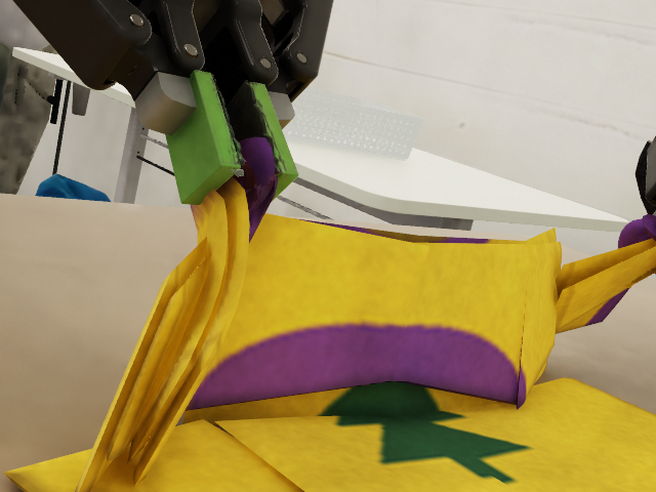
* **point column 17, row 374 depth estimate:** 35.7 cm
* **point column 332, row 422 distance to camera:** 36.8 cm
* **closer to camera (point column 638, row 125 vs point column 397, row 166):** point column 397, row 166
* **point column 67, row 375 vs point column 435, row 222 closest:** point column 67, row 375
